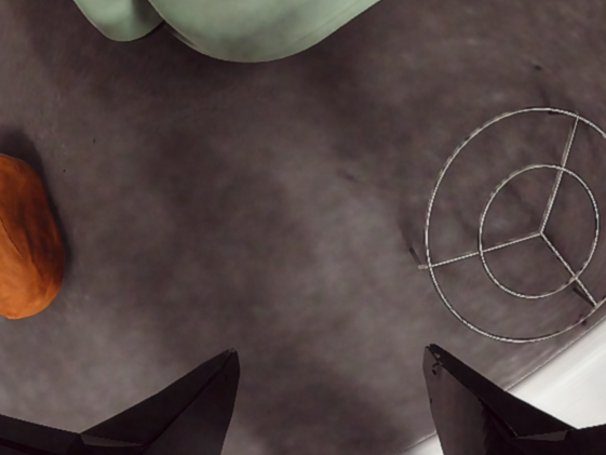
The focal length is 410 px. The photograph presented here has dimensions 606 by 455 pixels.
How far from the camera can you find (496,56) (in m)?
0.173

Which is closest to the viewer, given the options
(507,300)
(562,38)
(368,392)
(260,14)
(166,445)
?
(166,445)

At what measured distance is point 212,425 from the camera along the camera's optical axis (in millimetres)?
99

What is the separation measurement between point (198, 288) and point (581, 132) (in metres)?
0.220

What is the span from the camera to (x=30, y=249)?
0.188 meters

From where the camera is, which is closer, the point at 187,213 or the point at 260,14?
the point at 260,14

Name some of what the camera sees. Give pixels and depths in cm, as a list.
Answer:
- orange brown potato (12, 219): 18.0 cm
- wire steaming rack (480, 250): 16.4 cm

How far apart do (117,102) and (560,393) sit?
1.012 ft

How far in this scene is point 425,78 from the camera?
180mm

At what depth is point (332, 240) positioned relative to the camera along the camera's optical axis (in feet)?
0.668

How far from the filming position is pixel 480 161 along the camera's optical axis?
0.609ft

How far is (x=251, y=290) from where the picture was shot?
215 millimetres

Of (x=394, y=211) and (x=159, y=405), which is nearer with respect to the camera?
(x=159, y=405)

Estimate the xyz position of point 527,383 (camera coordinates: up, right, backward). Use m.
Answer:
(-0.093, 0.133, -0.208)

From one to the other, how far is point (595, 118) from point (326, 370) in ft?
0.661

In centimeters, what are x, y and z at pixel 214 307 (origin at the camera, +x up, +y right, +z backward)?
(-4.3, -4.9, -22.0)

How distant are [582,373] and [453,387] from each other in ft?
0.578

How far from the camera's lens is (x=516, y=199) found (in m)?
0.187
